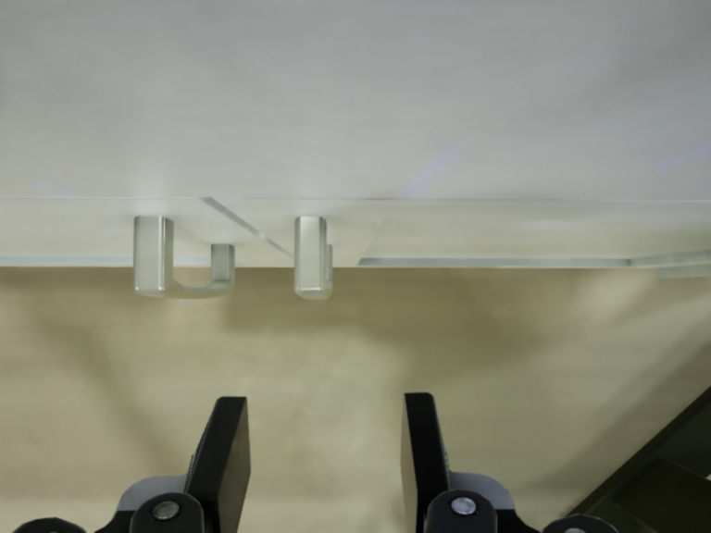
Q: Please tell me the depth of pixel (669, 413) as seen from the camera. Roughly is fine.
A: The camera is 35 in from pixel (669, 413).
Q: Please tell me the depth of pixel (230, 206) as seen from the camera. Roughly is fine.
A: The camera is 9 in from pixel (230, 206).
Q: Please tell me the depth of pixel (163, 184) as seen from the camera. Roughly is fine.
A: The camera is 7 in from pixel (163, 184).
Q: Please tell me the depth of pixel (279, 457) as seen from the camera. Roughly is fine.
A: The camera is 34 in from pixel (279, 457).
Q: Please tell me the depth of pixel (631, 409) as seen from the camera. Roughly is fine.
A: The camera is 35 in from pixel (631, 409).
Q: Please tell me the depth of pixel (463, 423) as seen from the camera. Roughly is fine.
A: The camera is 35 in from pixel (463, 423).
